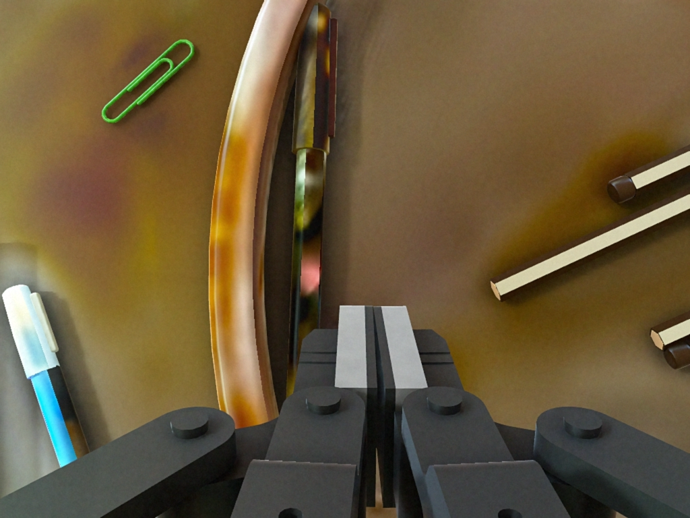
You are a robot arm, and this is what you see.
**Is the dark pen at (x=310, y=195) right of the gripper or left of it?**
I'm going with left.

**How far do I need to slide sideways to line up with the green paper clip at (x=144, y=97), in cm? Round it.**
8 centimeters to the left, roughly.

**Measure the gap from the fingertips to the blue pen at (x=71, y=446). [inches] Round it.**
The blue pen at (x=71, y=446) is 5 inches away.

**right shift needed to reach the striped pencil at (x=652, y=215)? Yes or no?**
Yes.

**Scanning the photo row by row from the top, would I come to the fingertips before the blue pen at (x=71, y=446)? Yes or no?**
Yes.

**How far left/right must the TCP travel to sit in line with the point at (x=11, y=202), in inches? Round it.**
Roughly 5 inches to the left for the point at (x=11, y=202).

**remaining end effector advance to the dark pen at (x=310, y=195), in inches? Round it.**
I'd say 3 inches.

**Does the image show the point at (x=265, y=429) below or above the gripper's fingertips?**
In the image, the point at (x=265, y=429) is below the gripper's fingertips.

